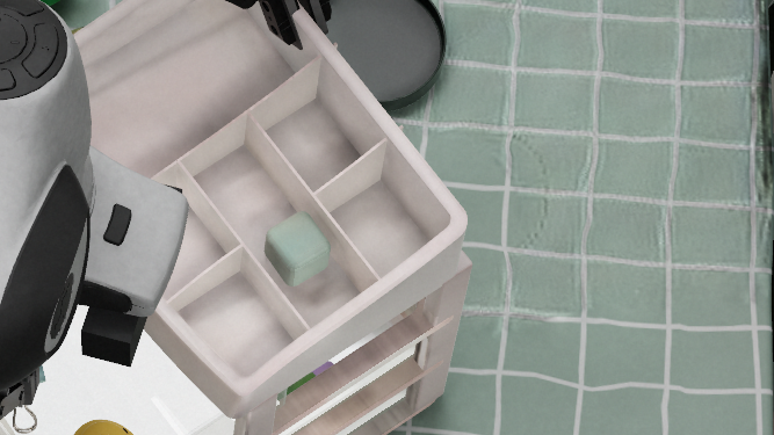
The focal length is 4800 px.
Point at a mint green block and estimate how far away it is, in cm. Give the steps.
Pixel: (298, 232)
Edge pixels: (279, 222), (315, 274)
Apparent size = √((315 - 279)² + (274 - 222)²) = 63 px
True size ≈ 3.5 cm
Distance from the camera = focal length · true size / apparent size = 4800 · 3.5 / 63 = 266.7 cm
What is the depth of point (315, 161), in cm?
254.0
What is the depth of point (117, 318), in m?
2.336
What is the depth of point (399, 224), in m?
2.529
